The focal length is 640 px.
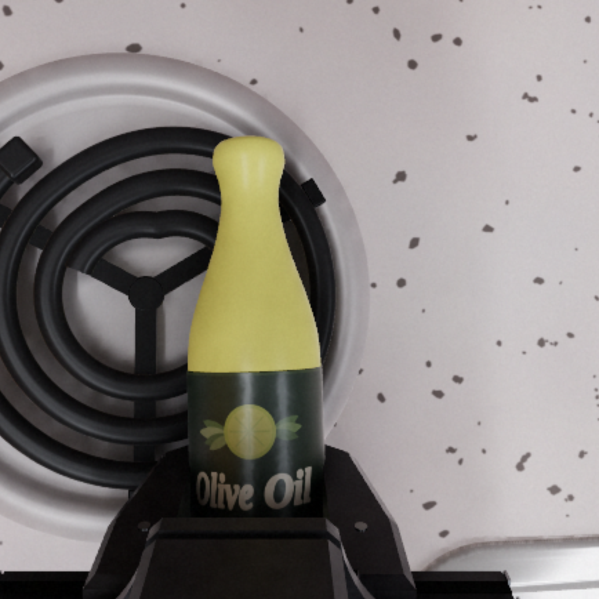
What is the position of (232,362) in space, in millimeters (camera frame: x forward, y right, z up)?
(141, -15, -14)

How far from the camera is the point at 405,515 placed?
19.5 centimetres

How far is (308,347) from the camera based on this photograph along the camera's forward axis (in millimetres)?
148

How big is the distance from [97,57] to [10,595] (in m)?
0.138

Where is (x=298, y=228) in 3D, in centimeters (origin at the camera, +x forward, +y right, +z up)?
(18.1, 0.0, 2.0)

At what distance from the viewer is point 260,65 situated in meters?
0.194

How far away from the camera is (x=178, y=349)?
7.21 inches

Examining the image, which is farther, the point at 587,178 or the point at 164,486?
the point at 587,178

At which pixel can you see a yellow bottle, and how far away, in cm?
(247, 443), 14.0 cm

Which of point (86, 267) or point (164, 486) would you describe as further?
point (86, 267)

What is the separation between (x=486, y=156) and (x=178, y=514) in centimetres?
14.3

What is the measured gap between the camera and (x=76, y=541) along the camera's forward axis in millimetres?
179

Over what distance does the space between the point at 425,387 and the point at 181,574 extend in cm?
12.7

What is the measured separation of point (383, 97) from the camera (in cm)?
20.0

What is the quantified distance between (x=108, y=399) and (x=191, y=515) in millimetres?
47

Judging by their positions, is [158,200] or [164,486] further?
[158,200]

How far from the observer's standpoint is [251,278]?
0.479 ft

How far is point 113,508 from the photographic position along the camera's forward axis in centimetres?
17.3
